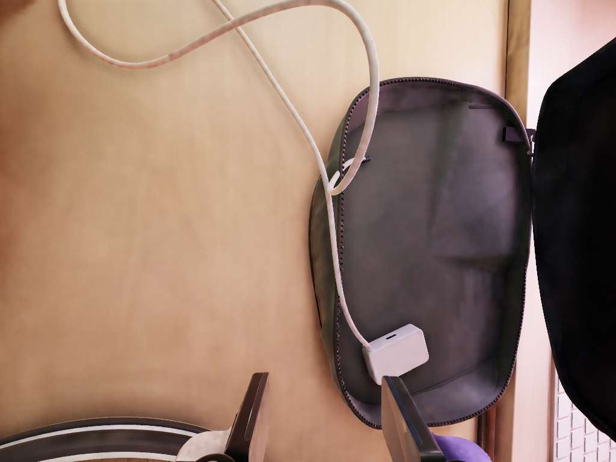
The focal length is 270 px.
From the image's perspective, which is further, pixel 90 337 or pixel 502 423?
pixel 502 423

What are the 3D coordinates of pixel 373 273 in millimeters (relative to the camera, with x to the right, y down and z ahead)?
(47, 30, 194)

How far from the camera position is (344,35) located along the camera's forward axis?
18.8 cm

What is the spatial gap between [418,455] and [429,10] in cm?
27.6

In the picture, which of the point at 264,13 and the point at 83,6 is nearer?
the point at 264,13

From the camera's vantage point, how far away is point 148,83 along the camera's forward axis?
151mm

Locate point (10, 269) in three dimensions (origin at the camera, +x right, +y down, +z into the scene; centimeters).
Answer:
(-14.7, 1.9, 13.5)

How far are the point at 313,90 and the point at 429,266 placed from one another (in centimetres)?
15.2

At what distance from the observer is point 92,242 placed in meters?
0.145

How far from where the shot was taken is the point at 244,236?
0.171 metres

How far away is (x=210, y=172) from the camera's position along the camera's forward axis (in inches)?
6.43

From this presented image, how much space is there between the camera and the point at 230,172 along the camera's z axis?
6.57 inches

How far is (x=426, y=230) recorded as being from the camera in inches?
8.07

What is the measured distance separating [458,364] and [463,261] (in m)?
0.084

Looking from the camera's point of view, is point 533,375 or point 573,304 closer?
point 573,304

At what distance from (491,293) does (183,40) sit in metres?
0.285

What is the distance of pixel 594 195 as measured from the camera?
0.558ft
